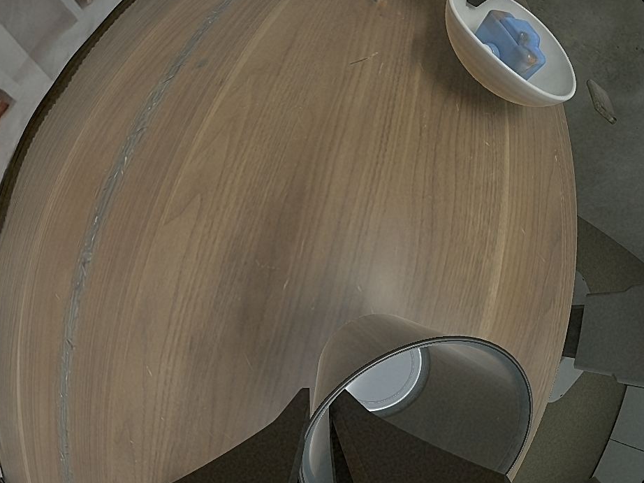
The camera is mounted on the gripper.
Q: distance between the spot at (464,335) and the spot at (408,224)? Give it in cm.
Around 9.9 centimeters, point to point.
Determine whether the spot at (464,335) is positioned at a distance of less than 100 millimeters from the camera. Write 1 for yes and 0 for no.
0
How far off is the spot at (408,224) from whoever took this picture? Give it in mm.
About 209 millimeters from the camera.
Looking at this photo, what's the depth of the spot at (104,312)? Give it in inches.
Depth: 7.4 inches.
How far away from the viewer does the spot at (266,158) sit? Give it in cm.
That's 21.7 centimeters.
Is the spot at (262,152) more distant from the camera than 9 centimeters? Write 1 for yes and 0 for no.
1
